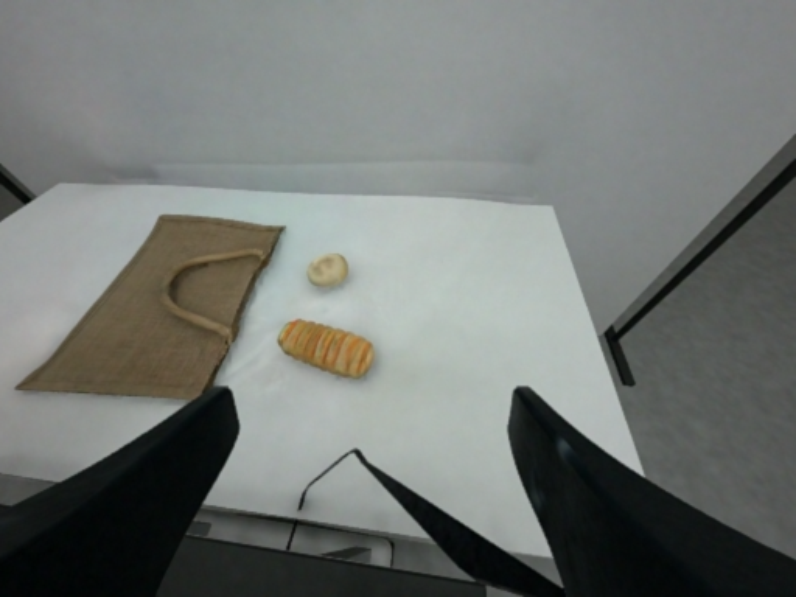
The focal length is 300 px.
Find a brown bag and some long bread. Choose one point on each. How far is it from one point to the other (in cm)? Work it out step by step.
Brown bag: pixel (173, 352), depth ≈ 45.5 cm
Long bread: pixel (305, 341), depth ≈ 43.4 cm
Gap across the image ≈ 21.0 cm
Depth gap = 45.5 − 43.4 = 2.1 cm
Distance = √(gap across the image² + depth gap²) = √(21.0² + 2.1²) = 21.1 cm
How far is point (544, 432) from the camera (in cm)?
8.4
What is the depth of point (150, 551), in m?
0.073
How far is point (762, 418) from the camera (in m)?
1.084
